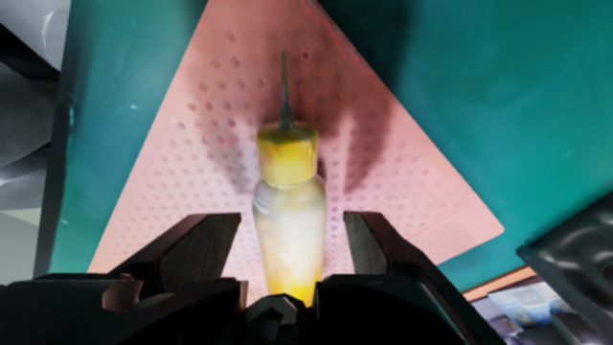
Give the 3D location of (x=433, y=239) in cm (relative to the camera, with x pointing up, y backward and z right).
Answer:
(-4.3, -12.3, 8.1)

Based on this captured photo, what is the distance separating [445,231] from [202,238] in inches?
5.27

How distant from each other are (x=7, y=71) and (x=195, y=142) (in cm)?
17.5

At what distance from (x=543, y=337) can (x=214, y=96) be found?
26.5 cm

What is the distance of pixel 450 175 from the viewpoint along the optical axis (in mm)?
98

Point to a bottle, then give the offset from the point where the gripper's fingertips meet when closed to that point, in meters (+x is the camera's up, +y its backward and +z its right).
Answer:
(299, 231), offset (-0.006, 0.019, 0.003)

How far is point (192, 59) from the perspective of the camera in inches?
2.86

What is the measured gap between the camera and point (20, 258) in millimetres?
1095

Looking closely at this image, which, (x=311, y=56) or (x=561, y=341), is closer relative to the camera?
(x=311, y=56)

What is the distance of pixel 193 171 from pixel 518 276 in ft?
0.773

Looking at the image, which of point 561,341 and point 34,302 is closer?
point 34,302

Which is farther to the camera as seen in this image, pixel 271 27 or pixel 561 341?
pixel 561 341

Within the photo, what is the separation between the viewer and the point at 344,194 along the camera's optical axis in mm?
105

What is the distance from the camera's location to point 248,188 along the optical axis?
4.09 inches

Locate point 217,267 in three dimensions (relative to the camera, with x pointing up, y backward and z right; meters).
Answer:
(-0.035, -0.072, -0.033)

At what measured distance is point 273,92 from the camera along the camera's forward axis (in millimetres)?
78

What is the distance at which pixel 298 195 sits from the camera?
0.074 meters

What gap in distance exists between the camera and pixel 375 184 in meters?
0.102

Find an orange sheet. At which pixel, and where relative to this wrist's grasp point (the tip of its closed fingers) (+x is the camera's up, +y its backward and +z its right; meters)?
[527,273], offset (-0.057, -0.047, 0.169)
